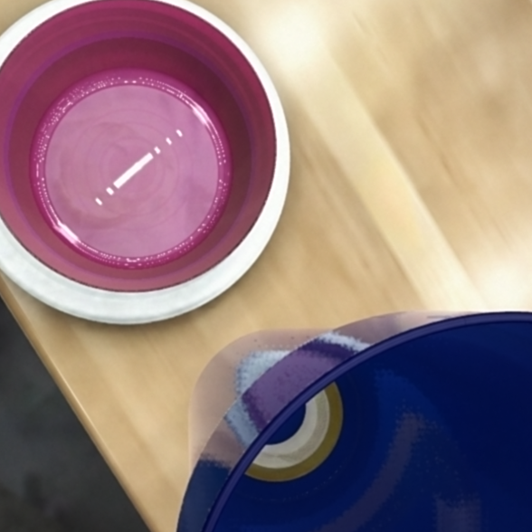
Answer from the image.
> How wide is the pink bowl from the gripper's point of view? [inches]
5 inches
